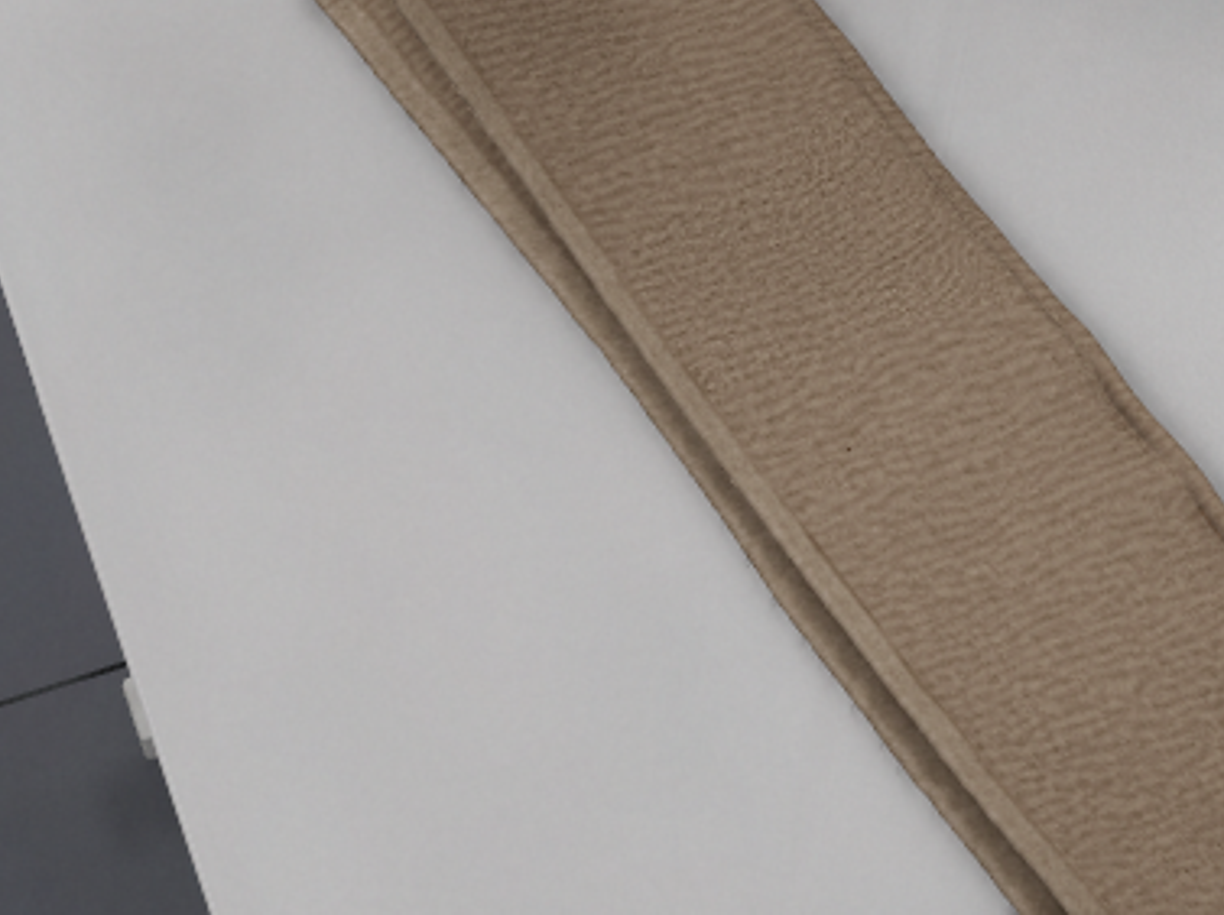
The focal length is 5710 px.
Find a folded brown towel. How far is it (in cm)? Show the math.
Pixel: (852, 462)
Endpoints: (759, 576), (1074, 317)
Size in pixels = sqrt((1074 - 759)^2 + (576 - 317)^2) = 408 px
Actual size: about 17.2 cm
Distance from the camera = focal length * actual size / size in pixels = 5710 * 17.2 / 408 = 240.7 cm
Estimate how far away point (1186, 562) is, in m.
2.251
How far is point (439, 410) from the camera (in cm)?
235.2
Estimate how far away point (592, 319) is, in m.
2.364
